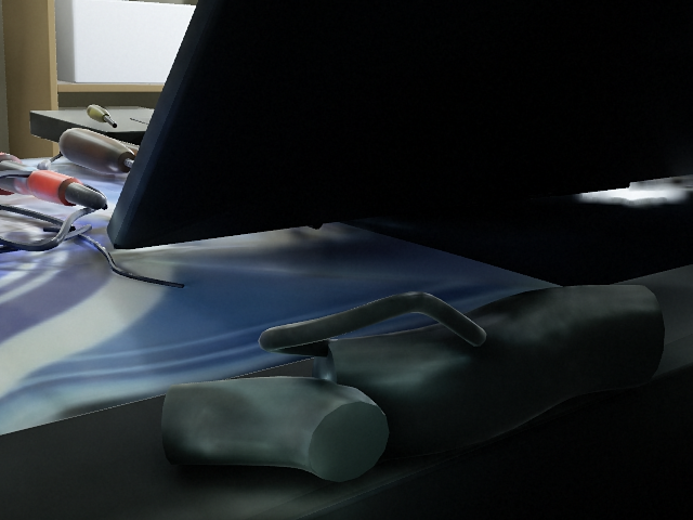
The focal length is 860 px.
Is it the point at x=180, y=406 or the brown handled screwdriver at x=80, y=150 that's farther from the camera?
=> Between the point at x=180, y=406 and the brown handled screwdriver at x=80, y=150, the greater distance from the camera belongs to the brown handled screwdriver at x=80, y=150.
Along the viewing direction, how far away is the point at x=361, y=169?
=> The camera is separated from the point at x=361, y=169 by 52.8 cm.
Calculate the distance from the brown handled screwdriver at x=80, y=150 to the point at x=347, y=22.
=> Measured point to point, the brown handled screwdriver at x=80, y=150 and the point at x=347, y=22 are 39.8 cm apart.
